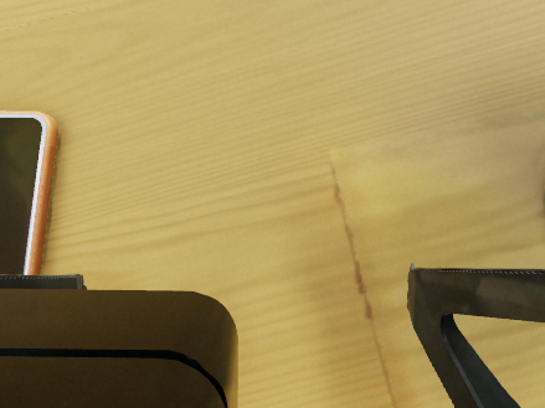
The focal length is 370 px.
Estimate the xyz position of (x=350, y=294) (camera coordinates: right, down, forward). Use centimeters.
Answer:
(3.8, 4.4, 18.9)

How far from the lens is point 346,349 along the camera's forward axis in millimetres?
187

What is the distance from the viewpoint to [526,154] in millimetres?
192

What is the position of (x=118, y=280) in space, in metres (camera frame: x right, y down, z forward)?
(-0.080, 0.039, 0.193)

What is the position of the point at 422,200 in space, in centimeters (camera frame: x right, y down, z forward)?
(7.6, -0.3, 19.2)

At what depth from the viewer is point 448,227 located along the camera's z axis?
0.190 metres

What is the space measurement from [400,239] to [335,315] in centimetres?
5.0

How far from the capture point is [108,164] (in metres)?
0.198

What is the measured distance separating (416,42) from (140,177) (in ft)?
0.551

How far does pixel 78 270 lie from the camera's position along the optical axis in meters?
0.194

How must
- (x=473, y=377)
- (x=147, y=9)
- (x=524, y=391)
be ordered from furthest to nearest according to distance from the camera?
(x=147, y=9) > (x=524, y=391) > (x=473, y=377)

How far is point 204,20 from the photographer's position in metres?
0.204

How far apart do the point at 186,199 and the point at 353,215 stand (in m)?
0.087

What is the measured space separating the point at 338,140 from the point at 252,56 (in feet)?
0.222

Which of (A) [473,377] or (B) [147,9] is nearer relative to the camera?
(A) [473,377]

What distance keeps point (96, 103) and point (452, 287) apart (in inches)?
7.72

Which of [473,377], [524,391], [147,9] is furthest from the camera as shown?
[147,9]

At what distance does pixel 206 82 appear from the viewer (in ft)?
0.657

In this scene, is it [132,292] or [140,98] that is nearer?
[132,292]

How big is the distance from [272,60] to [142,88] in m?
0.075

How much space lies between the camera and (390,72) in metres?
0.198

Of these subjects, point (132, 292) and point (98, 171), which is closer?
point (132, 292)

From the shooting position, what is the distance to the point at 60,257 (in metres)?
0.194
